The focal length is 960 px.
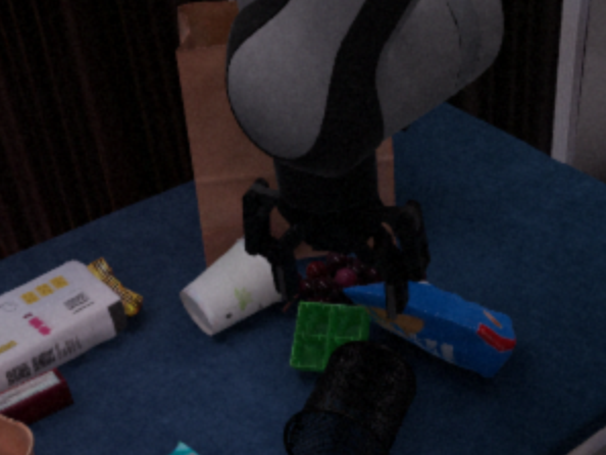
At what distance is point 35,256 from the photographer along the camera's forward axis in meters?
1.125

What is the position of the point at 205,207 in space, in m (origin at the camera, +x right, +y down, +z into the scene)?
(-0.099, -0.020, 1.023)

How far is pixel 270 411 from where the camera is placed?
880 millimetres

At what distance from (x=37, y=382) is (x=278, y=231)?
0.293 meters

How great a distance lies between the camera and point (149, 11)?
1.392m

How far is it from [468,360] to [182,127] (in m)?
0.762

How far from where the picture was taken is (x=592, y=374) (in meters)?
0.873

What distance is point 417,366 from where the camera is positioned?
2.981 feet

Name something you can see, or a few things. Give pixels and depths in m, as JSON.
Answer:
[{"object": "black mesh pen holder", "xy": [356, 362], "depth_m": 0.800}]

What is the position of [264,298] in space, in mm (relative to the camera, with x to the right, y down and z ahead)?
(-38, 72, 968)

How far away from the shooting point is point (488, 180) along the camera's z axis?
116.9 centimetres

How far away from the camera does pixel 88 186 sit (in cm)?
142.3

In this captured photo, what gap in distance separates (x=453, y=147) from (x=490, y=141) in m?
0.050

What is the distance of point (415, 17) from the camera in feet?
1.736

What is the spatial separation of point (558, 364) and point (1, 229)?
800 millimetres
